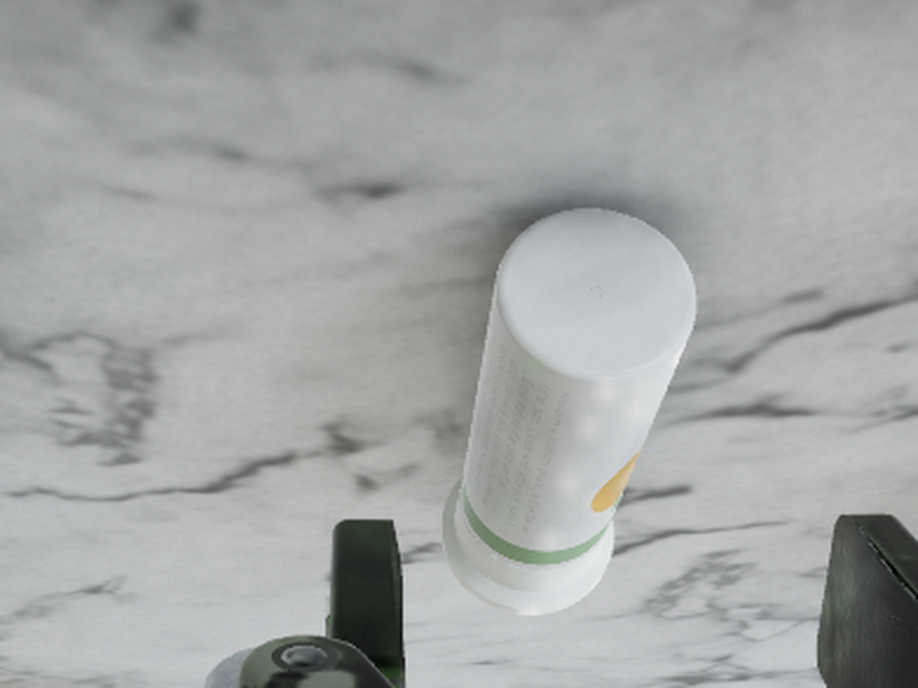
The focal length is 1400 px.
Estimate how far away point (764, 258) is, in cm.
21.8
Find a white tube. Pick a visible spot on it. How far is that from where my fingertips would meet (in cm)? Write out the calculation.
Where the fingertips would meet: at (603, 578), depth ≈ 17.3 cm
White tube: at (598, 335), depth ≈ 19.4 cm
Forward = object depth - fingertip depth = 19.4 - 17.3 = 2.1 cm
Right of the fingertips ≈ 0.2 cm
Down from the fingertips ≈ -3.3 cm
Total distance = sqrt(forward^2 + right^2 + down^2) = sqrt(2.1^2 + 0.2^2 + (-3.3)^2) = 3.9 cm
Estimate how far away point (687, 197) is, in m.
0.202
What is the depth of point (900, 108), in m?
0.185
